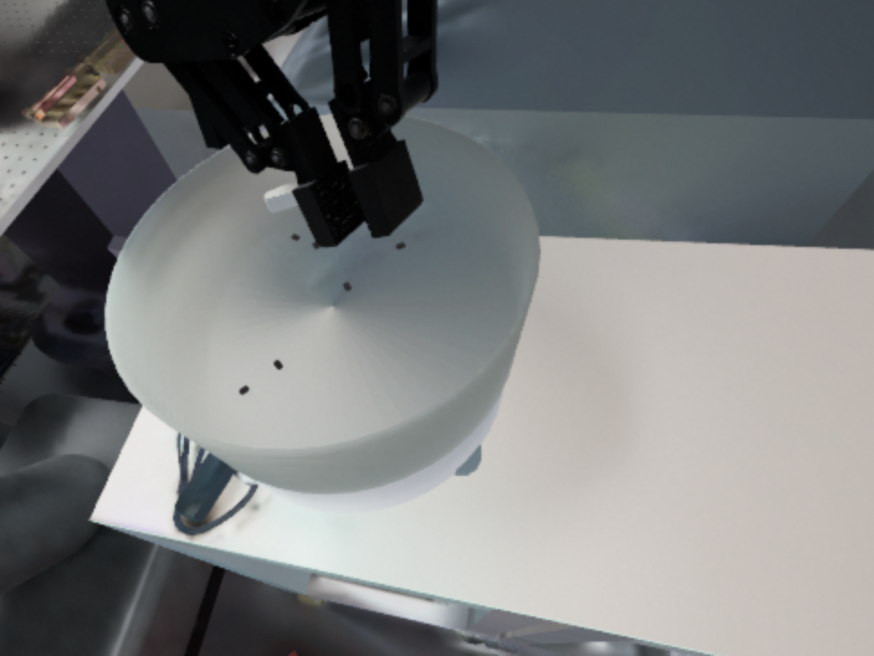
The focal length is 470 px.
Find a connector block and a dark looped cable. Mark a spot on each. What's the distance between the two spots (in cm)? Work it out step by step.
Connector block: pixel (78, 83), depth ≈ 66.6 cm
Dark looped cable: pixel (217, 478), depth ≈ 38.1 cm
Offset in the image plane ≈ 58.8 cm
Depth offset = 66.6 - 38.1 = 28.5 cm
Straight-line distance = √(offset in the image plane² + depth offset²) = √(58.8² + 28.5²) = 65.3 cm
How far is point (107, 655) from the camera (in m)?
0.761
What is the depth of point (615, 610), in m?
0.315
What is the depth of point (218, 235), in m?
0.391
